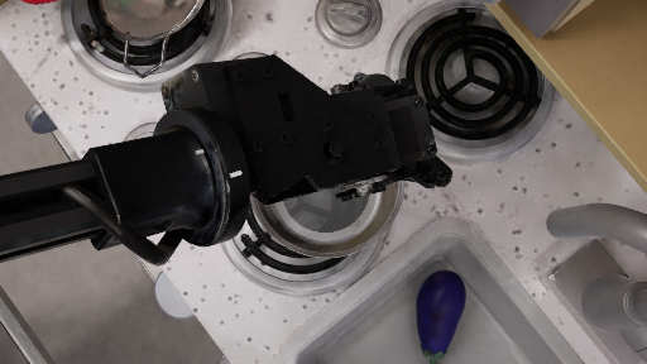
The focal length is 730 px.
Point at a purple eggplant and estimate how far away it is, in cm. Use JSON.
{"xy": [439, 301], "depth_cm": 58.0}
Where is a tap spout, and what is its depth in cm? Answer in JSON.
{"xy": [629, 228], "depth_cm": 36.8}
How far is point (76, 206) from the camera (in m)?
0.214
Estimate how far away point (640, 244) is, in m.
0.365
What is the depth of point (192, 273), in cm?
55.5
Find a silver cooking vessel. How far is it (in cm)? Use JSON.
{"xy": [130, 22], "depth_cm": 55.8}
